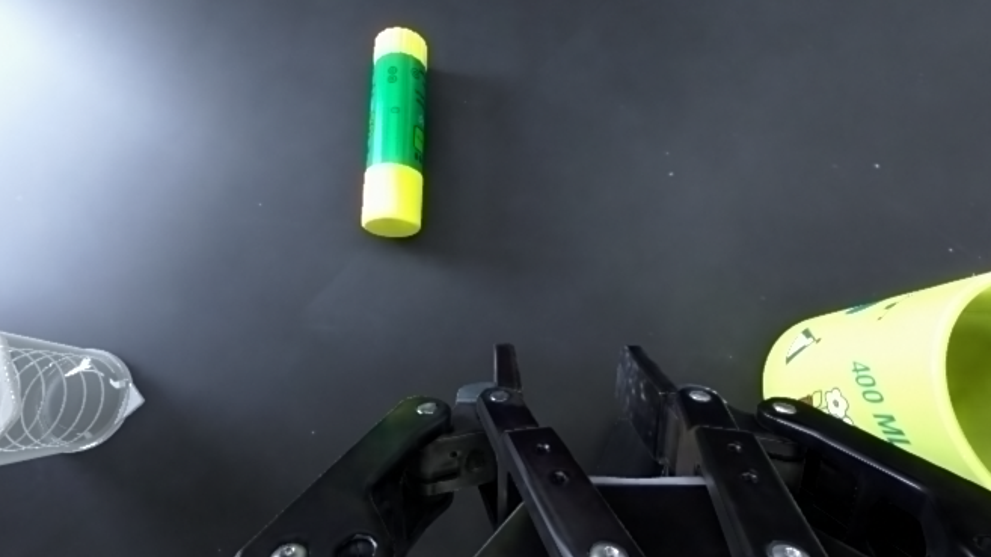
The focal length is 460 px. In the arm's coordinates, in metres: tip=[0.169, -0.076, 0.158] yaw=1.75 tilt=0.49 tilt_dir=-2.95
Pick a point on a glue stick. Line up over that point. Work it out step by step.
Glue stick: at (397, 74)
Where the gripper would land: (539, 377)
Error right in the picture ~ -0.076 m
Error up in the picture ~ 0.159 m
Picture right, in the arm's axes = (cos(yaw), sin(yaw)) = (cos(1.75), sin(1.75)) = (-0.178, 0.984)
Picture up, in the arm's axes = (-sin(yaw), cos(yaw)) = (-0.984, -0.178)
Move = error right * picture right + error up * picture up = -0.076 * (-0.178, 0.984) + 0.159 * (-0.984, -0.178) = (-0.143, -0.103) m
New position = tip + move = (0.169, -0.076) + (-0.143, -0.103) = (0.026, -0.179) m
Length of the move = sqrt((-0.143)**2 + (-0.103)**2) = 0.176 m
Already lined up (within 0.02 m)? 0.176 >= 0.02, so no
